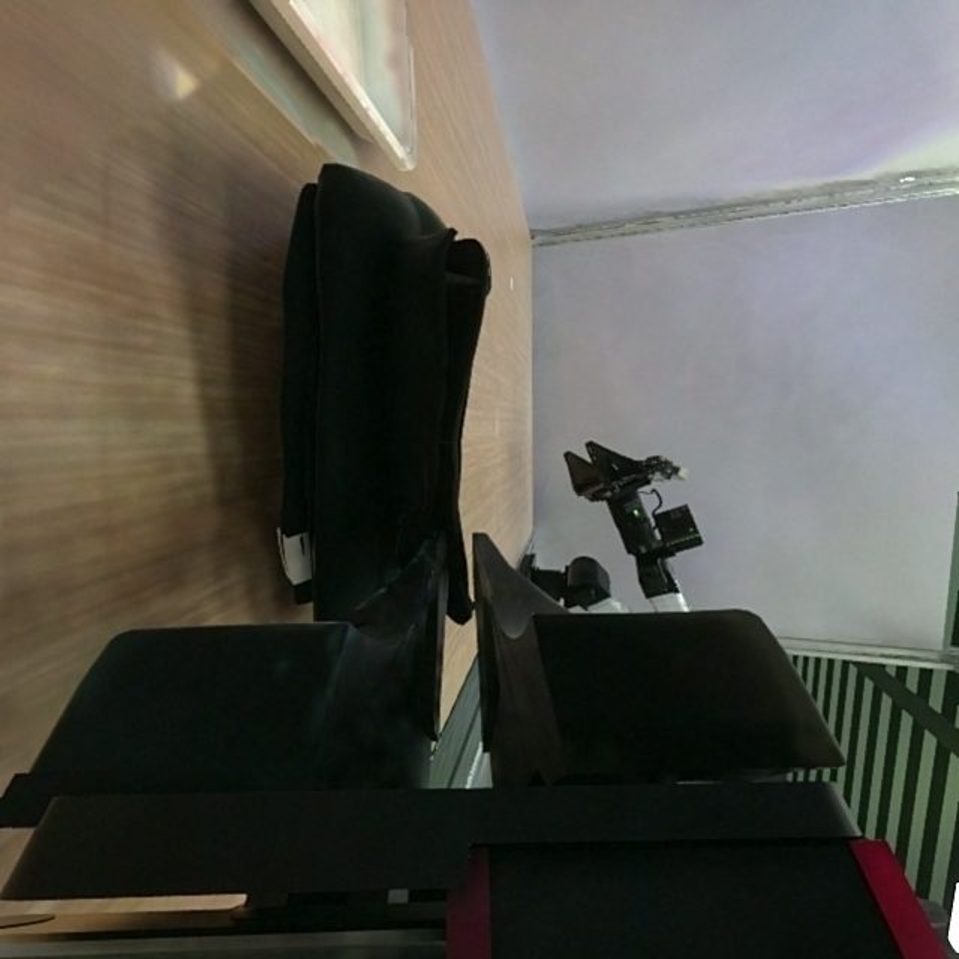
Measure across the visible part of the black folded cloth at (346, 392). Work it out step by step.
Physical size ≈ 5.7 cm
Edges: (280, 390), (468, 396)
Size in pixels = √((468 - 280)² + (396 - 390)²) = 188 px
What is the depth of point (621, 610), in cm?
75.1
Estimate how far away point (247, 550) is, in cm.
14.1
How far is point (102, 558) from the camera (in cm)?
9.8
